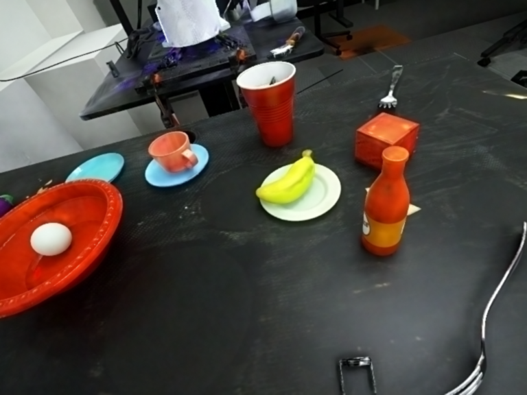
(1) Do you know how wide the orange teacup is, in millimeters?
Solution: 53 mm.
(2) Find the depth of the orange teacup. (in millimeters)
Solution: 379 mm.
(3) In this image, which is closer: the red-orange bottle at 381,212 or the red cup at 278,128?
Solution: The red-orange bottle.
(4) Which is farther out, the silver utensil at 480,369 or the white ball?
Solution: The white ball.
